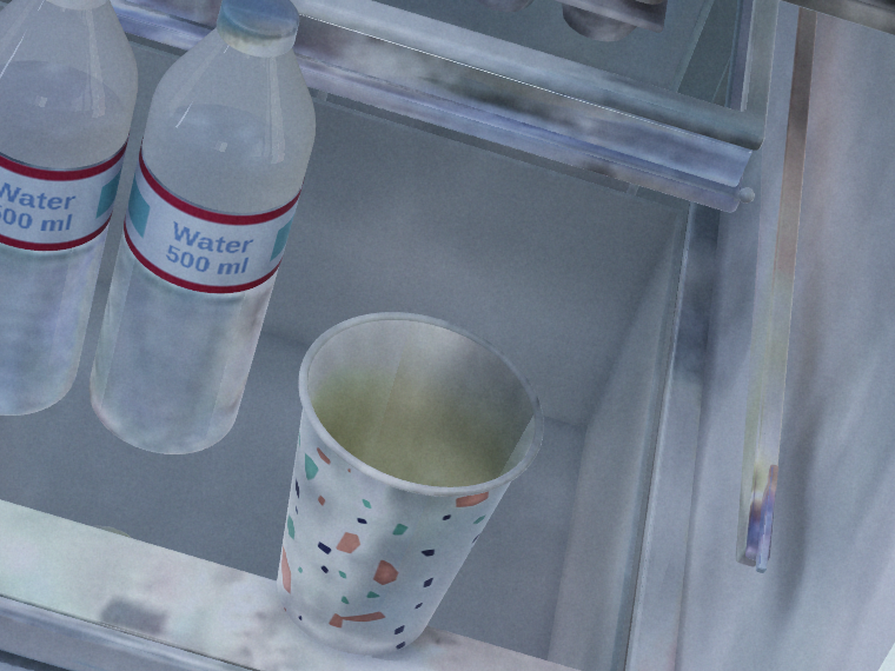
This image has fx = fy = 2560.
Q1. Ignore everything else; how wide is the water bottle near (179,272), in centimeters?
A1. 6.1

Q2. Would a ruler show the paper cup as wider than 10 cm?
A2. no

Q3. The paper cup, length end to end, in centimeters?
A3. 13.0

